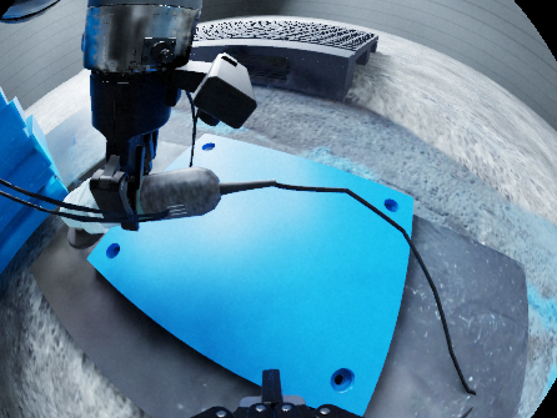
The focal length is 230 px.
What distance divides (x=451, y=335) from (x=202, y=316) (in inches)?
14.16

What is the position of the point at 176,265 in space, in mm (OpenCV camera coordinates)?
(-140, 77, 287)

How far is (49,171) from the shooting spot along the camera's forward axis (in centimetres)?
31.8

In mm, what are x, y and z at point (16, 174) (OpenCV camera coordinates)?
(-557, -87, 251)

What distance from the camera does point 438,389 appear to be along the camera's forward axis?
189mm

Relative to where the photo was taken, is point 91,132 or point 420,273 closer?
point 420,273

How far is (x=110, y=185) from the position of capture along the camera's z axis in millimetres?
135

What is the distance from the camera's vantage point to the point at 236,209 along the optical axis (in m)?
0.350

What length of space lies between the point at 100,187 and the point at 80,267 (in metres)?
0.304

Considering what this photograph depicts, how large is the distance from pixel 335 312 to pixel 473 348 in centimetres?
26.0

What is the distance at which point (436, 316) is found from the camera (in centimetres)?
26.0

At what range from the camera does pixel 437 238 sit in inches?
13.63

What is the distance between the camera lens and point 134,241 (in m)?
0.307

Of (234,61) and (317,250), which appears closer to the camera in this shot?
(234,61)

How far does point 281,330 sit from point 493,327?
14.85 inches

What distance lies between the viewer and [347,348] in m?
0.223
